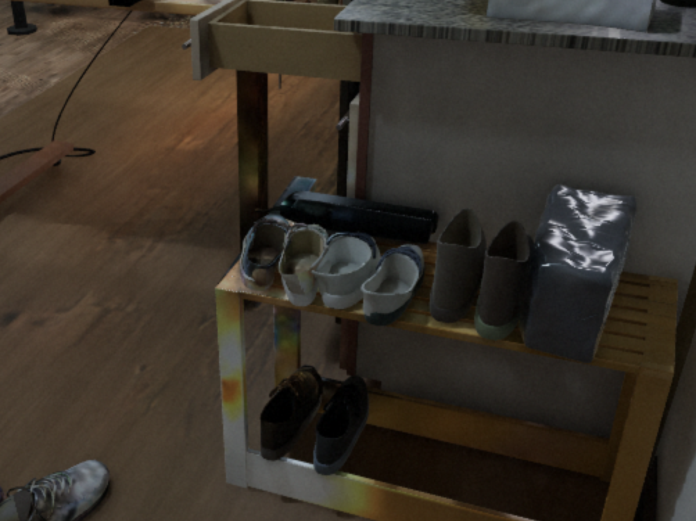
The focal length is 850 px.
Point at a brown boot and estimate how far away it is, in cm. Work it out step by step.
Location: (492, 306)
Endpoints: (493, 339), (514, 220)
Apparent size = √((514 − 493)² + (339 − 220)²) = 121 px
Real size ≈ 18.5 cm
Distance = focal length × real size / apparent size = 850 × 18.5 / 121 = 130.0 cm
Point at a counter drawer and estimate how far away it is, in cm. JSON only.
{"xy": [305, 43], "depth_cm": 150.2}
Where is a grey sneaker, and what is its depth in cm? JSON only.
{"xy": [61, 503], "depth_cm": 158.5}
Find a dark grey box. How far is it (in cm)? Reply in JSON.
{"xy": [591, 254], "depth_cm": 121.3}
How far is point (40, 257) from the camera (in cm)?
247.7
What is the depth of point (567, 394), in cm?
162.6
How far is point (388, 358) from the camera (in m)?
1.743
